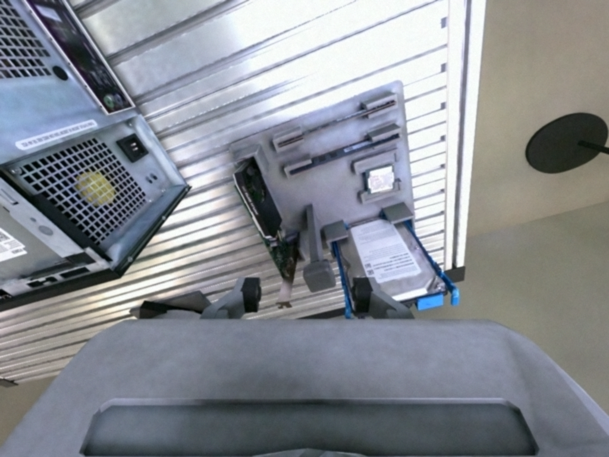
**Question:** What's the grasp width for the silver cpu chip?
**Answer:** 3.7 centimeters

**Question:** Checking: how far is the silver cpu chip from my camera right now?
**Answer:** 31.8 centimeters

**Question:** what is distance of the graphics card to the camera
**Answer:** 26.7 centimeters

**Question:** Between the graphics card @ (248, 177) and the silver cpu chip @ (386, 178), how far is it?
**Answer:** 18.0 centimeters

